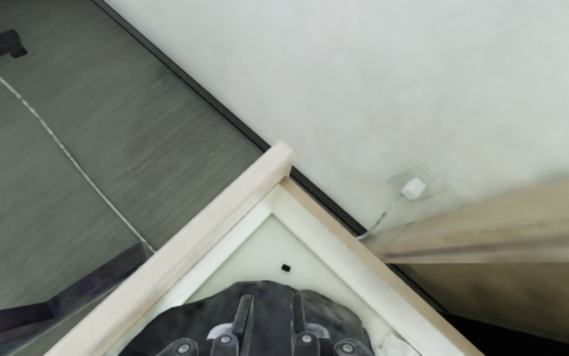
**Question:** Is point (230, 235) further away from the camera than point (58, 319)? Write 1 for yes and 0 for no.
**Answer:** 0

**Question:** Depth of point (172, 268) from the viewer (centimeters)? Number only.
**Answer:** 17.4

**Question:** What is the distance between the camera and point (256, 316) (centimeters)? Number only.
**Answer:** 28.7

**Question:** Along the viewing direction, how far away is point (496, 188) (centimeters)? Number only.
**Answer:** 38.4

